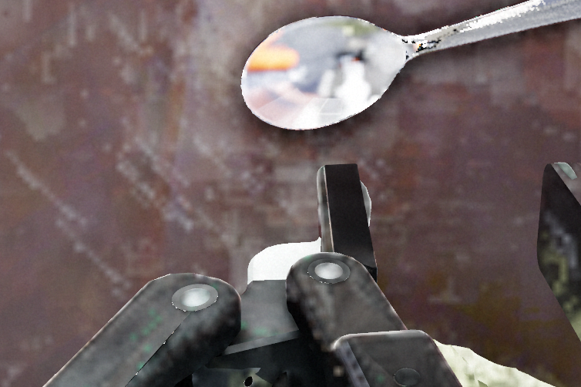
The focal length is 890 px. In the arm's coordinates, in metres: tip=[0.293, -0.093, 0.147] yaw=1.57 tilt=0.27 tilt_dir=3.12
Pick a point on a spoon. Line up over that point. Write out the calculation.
Spoon: pixel (345, 82)
Spot straight below the gripper: (385, 151)
Offset right in the image ≈ -0.011 m
Offset up in the image ≈ 0.021 m
Image right, in the arm's axes = (cos(yaw), sin(yaw)) = (cos(1.57), sin(1.57)) = (0.001, 1.000)
Image up, in the arm's axes = (-sin(yaw), cos(yaw)) = (-1.000, 0.001)
Move = offset right * image right + offset up * image up = -0.011 * (0.001, 1.000) + 0.021 * (-1.000, 0.001) = (-0.021, -0.011) m
Target = tip + move = (0.293, -0.093) + (-0.021, -0.011) = (0.272, -0.104) m
Length of the move = sqrt((-0.021)^2 + (-0.011)^2) = 0.024 m
Already lined up (within 0.02 m)? 0.024 >= 0.02, so no
